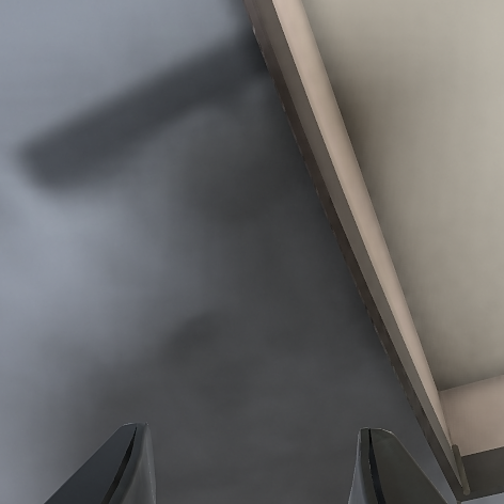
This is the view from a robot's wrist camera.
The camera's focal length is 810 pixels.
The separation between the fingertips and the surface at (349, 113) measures 3.2 inches.
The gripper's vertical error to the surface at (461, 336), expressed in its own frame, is 1.2 inches down.
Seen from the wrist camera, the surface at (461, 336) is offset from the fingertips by 1.7 inches right.
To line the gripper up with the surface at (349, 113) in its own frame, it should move 0.7 inches right and 0.7 inches up.
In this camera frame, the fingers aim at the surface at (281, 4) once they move up.
